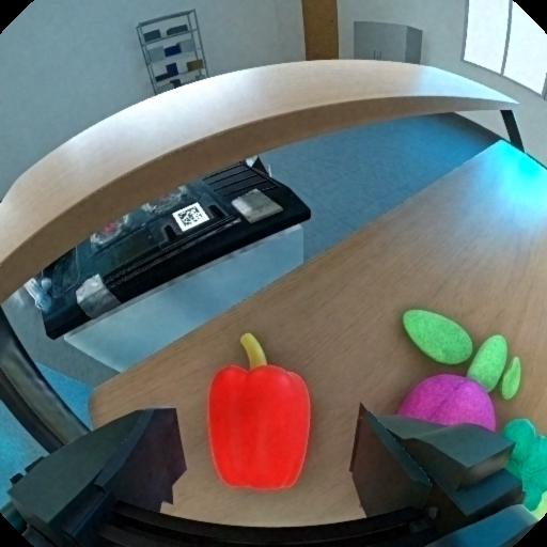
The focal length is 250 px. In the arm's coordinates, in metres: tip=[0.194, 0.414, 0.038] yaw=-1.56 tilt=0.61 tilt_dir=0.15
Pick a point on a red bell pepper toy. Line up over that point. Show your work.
Red bell pepper toy: at (240, 426)
Where the gripper would land: (273, 445)
Gap right in the picture ~ -0.012 m
Gap up in the picture ~ 0.007 m
Picture right, in the arm's axes = (cos(yaw), sin(yaw)) = (cos(-1.56), sin(-1.56)) = (0.011, -1.000)
Picture up, in the arm's axes = (-sin(yaw), cos(yaw)) = (1.000, 0.011)
Move = gap right * picture right + gap up * picture up = -0.012 * (0.011, -1.000) + 0.007 * (1.000, 0.011) = (0.007, 0.012) m
Goal = tip + move = (0.194, 0.414) + (0.007, 0.012) = (0.201, 0.426) m
Length of the move = sqrt(0.007**2 + 0.012**2) = 0.014 m
Lined up before the move (within 0.02 m)? 0.014 < 0.02, so yes
